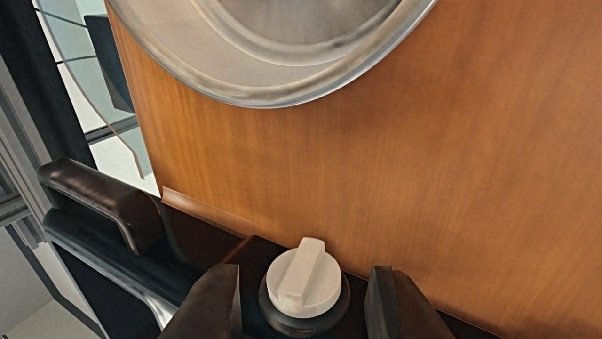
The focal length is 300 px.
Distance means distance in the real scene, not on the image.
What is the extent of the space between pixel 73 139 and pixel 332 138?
0.25 metres

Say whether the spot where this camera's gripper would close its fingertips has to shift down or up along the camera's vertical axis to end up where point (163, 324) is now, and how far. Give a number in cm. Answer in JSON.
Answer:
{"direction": "down", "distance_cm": 3.1}

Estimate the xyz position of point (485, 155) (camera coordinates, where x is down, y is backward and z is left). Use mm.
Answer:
(-4, -78, -48)

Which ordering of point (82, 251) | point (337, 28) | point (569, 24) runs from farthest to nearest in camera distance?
1. point (82, 251)
2. point (337, 28)
3. point (569, 24)

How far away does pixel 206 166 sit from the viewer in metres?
0.14

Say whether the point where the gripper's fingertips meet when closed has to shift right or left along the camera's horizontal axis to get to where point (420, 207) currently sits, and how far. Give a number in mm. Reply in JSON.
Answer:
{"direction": "right", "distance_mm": 36}

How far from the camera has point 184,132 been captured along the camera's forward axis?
0.449 feet

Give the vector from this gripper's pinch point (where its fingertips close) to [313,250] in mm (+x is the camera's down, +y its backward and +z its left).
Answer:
(-10, -13, -3)

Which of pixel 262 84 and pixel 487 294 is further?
pixel 487 294

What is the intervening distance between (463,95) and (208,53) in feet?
0.23

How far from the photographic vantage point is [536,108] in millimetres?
68

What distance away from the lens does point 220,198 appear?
147 mm

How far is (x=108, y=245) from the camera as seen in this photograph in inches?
5.76

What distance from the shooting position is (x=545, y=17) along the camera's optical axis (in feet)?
0.20

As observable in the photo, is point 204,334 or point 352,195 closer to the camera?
point 204,334

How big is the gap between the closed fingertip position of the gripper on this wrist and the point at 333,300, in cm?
1.2

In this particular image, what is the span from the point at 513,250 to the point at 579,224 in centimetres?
1.7

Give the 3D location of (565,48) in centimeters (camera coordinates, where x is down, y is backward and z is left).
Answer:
(-2.5, -6.1, -5.4)

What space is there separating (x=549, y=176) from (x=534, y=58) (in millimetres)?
29

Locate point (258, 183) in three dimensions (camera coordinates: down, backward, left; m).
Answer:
(0.006, -0.128, 0.018)

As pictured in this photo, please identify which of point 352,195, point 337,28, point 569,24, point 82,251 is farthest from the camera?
point 82,251

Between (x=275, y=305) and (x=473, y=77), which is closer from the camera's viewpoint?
(x=473, y=77)

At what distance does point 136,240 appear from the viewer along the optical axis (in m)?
0.14

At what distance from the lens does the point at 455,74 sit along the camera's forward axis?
0.239 feet

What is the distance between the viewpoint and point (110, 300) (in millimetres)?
220

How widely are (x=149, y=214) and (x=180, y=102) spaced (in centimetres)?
5.3

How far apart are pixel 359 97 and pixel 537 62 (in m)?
0.04
